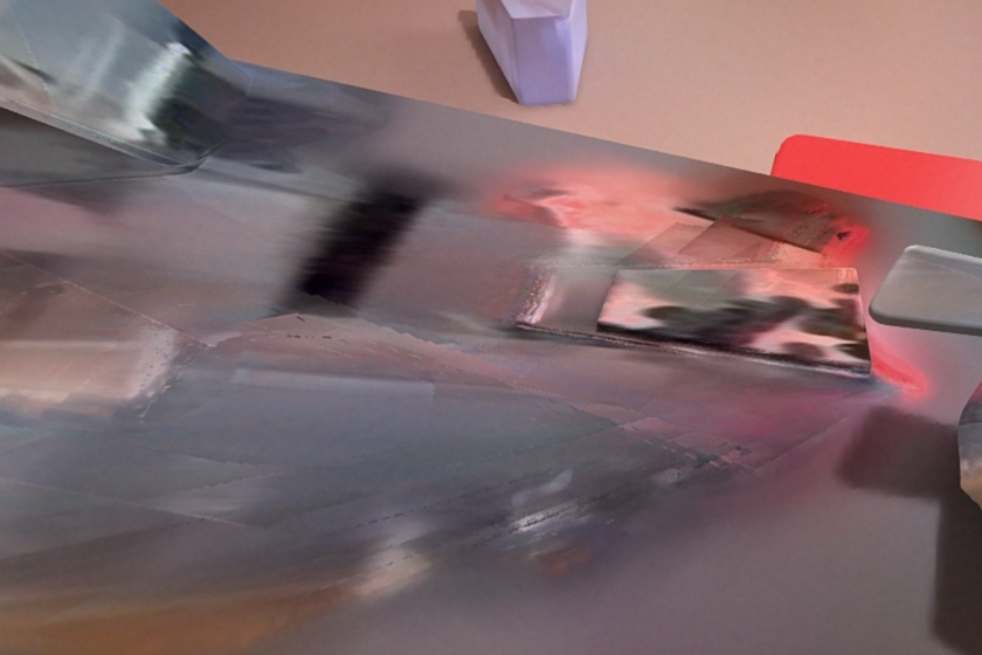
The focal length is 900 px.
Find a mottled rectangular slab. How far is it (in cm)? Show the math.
Location: (723, 304)
Edges: (612, 281), (865, 321)
Size in pixels = √((865 − 612)² + (321 − 281)²) = 256 px
True size ≈ 26.3 cm
Depth = focal length × true size ÷ size in pixels = 900 × 26.3 ÷ 256 = 92.5 cm
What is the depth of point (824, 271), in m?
0.954
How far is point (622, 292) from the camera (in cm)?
96.0
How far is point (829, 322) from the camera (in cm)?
91.1
